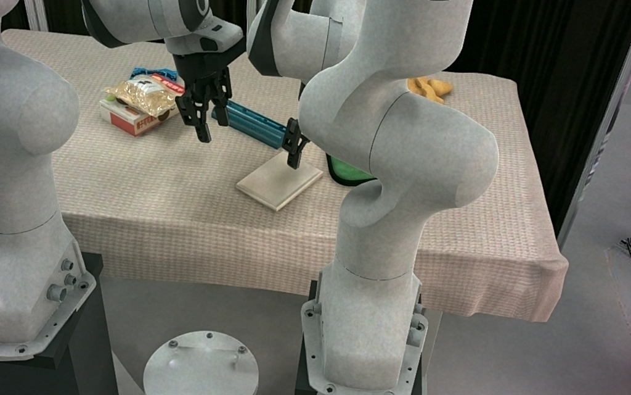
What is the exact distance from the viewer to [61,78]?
86.9cm

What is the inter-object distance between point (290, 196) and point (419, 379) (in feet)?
1.431

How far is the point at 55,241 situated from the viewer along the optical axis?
40.96 inches

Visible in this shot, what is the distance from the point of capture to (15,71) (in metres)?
0.844

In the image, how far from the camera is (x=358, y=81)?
0.815 metres

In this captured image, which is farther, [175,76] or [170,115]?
[175,76]

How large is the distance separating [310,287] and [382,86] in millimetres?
418

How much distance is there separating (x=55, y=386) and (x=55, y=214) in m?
0.316

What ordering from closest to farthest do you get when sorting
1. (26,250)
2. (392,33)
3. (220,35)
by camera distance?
(392,33), (26,250), (220,35)

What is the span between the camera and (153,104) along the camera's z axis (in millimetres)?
1408

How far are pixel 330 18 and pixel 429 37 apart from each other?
382 millimetres

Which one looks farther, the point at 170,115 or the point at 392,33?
the point at 170,115

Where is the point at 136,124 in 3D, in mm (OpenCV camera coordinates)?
(-344, -139, 1431)

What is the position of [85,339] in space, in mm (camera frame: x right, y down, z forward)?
(-365, 225, 1182)

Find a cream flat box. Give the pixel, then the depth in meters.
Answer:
[273,181], 1.353 meters

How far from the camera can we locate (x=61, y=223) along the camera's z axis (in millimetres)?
1062

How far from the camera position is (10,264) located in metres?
1.001

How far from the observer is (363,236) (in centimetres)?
93.0
